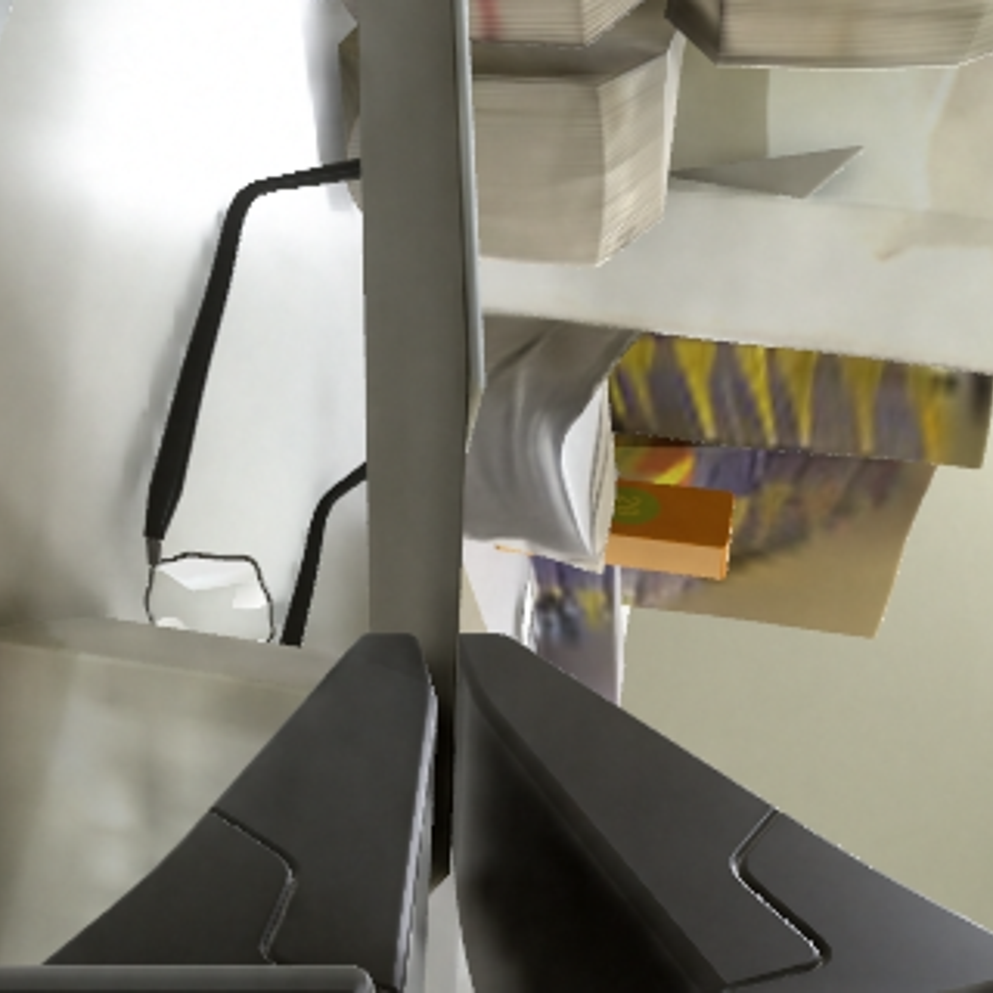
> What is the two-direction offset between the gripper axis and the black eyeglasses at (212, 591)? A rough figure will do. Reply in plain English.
You'd move 3 cm left and 11 cm down.
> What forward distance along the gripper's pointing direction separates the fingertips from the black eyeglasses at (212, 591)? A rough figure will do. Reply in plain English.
26 cm or so.
